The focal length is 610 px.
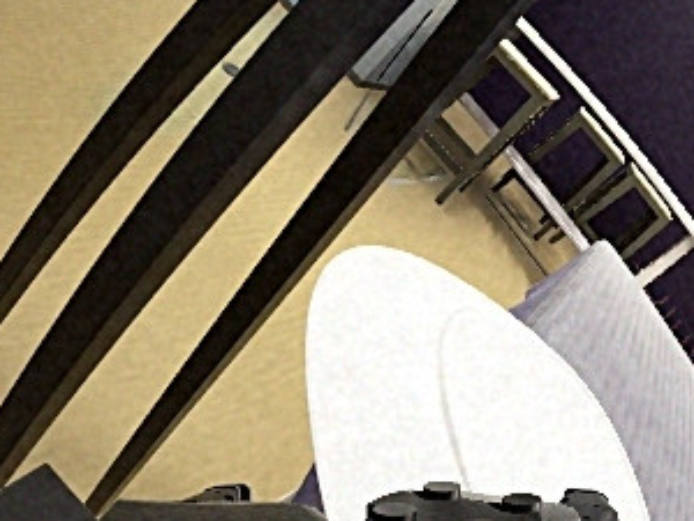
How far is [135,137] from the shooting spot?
354 mm

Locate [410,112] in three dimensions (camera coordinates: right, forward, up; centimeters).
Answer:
(3.5, 32.0, 8.0)

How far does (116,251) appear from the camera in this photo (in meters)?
0.258

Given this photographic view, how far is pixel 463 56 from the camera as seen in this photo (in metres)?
0.294

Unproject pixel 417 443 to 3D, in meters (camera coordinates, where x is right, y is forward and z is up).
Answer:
(0.019, 0.155, -0.048)

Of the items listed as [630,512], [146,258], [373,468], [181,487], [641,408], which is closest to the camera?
[373,468]

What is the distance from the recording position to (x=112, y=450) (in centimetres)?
87.1

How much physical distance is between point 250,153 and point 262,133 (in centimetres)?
1.2

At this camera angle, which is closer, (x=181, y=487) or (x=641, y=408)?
(x=641, y=408)

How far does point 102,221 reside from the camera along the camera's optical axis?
1.164 metres

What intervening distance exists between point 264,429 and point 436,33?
95.2 cm

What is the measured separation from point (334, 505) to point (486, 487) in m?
0.046

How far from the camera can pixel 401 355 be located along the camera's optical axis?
0.176m

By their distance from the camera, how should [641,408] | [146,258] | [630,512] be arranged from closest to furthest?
[630,512] → [146,258] → [641,408]

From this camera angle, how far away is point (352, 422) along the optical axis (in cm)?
15.4

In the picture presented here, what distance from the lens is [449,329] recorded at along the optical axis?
0.194 m

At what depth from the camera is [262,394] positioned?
1172 millimetres

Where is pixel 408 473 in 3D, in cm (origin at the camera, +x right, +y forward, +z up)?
(1.6, 14.8, -5.4)

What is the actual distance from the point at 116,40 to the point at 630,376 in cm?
169.2

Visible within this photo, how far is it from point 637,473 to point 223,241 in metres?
1.198

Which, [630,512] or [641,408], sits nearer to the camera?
[630,512]

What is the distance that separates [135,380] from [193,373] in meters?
0.555
